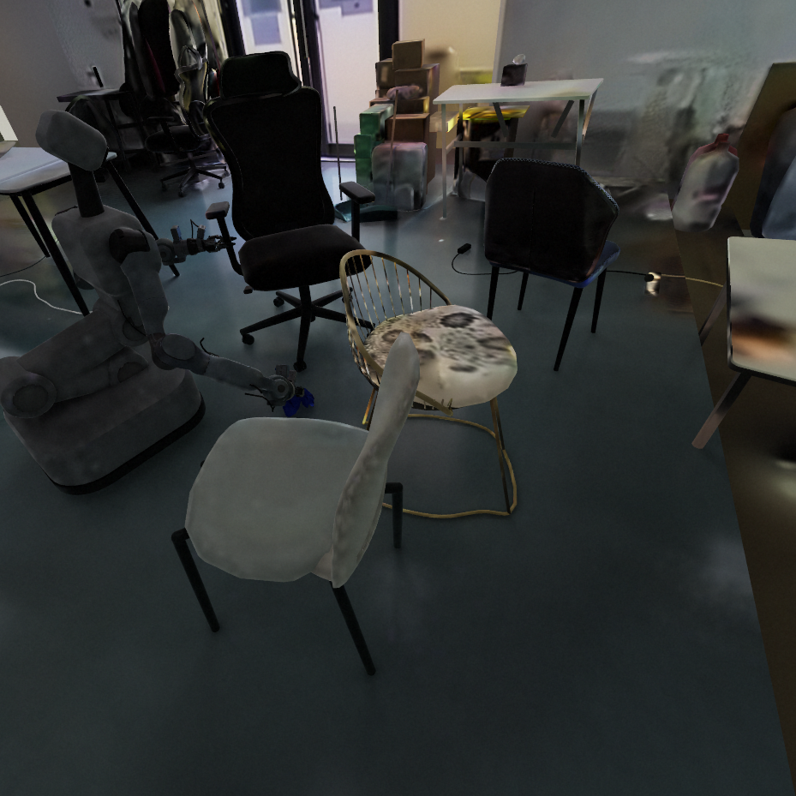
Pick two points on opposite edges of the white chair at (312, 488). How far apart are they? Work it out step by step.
Real size ≈ 49.2 cm
Edge pixels: (200, 465), (402, 507)
Apparent size = √((402 − 200)² + (507 − 465)²) = 206 px
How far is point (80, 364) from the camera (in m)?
1.526
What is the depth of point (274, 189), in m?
2.049
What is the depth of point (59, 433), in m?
1.475
